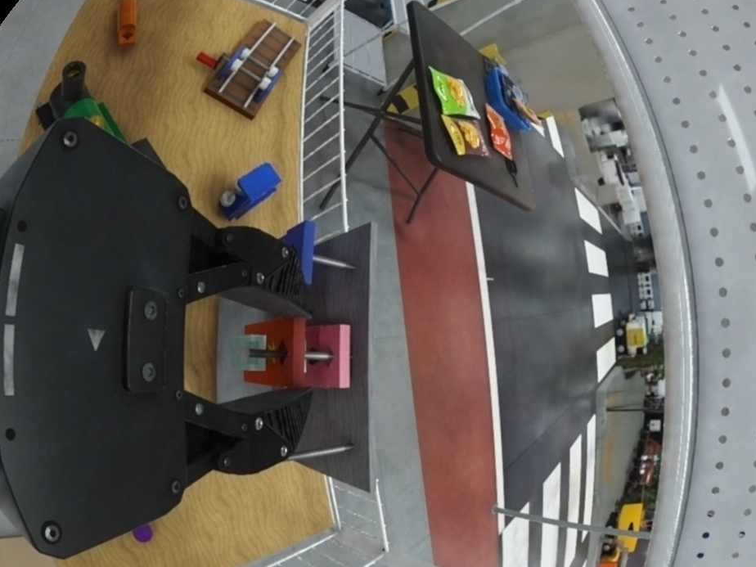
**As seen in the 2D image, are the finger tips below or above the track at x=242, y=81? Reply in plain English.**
The finger tips appear below the track at x=242, y=81 in the 2D image.

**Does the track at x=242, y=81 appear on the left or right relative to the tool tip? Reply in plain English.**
With the gripper as reference, the track at x=242, y=81 sits to the left.

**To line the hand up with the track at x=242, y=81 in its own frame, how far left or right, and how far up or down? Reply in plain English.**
The alignment correction needed for the track at x=242, y=81 in the end effector's frame is 129 mm left and 285 mm up.

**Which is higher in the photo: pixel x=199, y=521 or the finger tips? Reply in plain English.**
In the photo, the finger tips appear higher than pixel x=199, y=521.

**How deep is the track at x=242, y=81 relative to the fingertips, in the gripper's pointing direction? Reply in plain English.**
The axial distance from the jaws to the track at x=242, y=81 is 42 mm.

